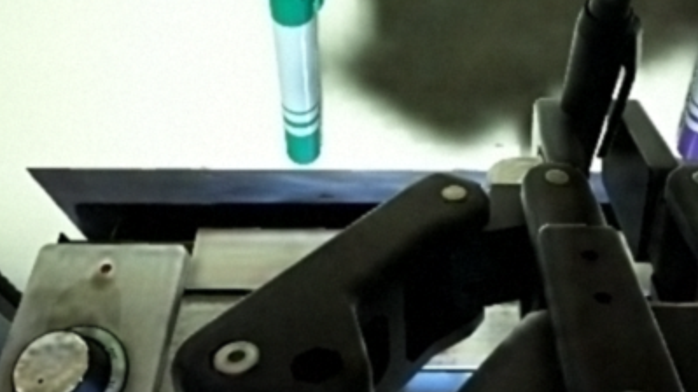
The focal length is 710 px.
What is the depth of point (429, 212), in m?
0.114
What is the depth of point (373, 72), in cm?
27.6
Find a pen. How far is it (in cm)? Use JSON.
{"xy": [597, 25], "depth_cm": 13.3}
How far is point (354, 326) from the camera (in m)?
0.089
